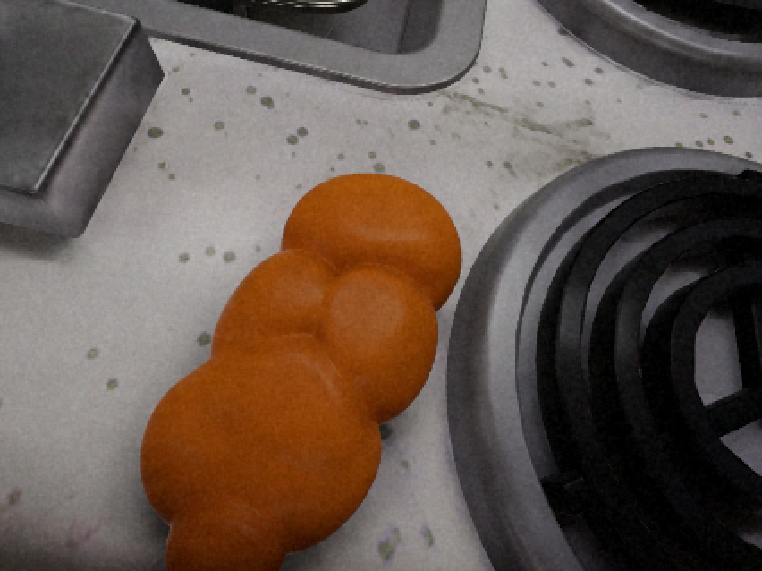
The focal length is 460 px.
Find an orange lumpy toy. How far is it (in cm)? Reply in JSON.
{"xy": [222, 444], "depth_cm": 6.9}
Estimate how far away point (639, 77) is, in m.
0.147
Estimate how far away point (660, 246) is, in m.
0.100
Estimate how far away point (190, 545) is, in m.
0.064
